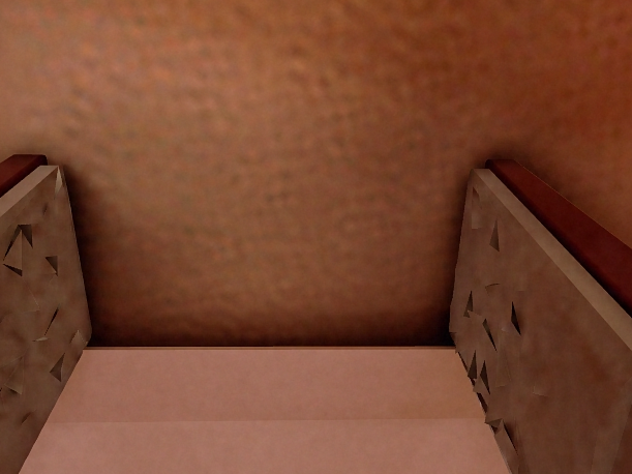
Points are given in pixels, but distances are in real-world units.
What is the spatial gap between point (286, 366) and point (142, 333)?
19 mm

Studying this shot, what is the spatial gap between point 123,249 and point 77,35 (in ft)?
0.079

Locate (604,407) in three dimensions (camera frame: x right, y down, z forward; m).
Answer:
(0.018, 0.011, 0.037)

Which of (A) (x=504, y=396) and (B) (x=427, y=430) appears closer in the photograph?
(A) (x=504, y=396)

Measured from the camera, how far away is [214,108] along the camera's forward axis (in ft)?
0.214

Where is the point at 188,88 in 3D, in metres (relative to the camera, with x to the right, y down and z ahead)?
(-0.013, -0.016, 0.064)

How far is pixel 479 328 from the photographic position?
0.206 ft

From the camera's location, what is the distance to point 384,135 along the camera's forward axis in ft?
0.220

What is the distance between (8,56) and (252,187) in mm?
28

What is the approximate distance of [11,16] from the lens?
0.061 m

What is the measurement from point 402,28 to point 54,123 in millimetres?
38

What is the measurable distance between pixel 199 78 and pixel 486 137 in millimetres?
32

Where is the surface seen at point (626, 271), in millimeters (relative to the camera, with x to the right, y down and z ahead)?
(23, 3, 43)

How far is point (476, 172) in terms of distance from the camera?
2.61 inches

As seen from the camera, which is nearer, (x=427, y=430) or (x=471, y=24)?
(x=471, y=24)

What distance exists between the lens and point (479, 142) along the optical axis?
0.068 meters

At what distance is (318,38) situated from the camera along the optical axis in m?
0.063

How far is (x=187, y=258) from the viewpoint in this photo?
73 millimetres

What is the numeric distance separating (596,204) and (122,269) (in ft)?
0.190

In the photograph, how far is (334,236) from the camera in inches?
2.84

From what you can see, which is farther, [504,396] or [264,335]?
[264,335]
